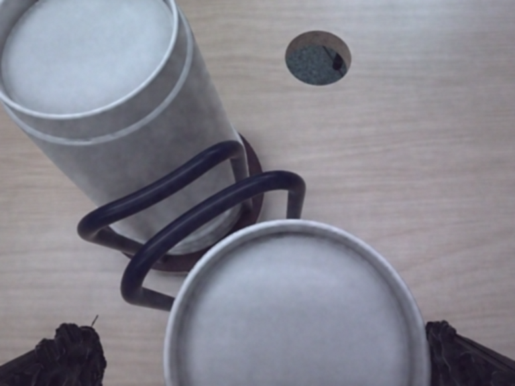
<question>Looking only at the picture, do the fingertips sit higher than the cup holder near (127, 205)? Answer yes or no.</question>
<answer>no</answer>
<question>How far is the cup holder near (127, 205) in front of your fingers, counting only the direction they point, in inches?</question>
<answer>~1.5 inches</answer>
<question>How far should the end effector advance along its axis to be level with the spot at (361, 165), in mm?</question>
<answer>~180 millimeters</answer>
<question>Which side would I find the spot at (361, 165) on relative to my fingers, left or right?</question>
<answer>right</answer>
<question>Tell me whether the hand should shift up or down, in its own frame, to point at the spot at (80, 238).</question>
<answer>down</answer>
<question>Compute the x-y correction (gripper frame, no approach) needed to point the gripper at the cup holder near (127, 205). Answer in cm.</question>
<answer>left by 4.1 centimeters, up by 2.1 centimeters</answer>
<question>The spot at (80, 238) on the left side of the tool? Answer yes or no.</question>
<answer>yes</answer>
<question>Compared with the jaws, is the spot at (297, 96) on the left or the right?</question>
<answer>right</answer>
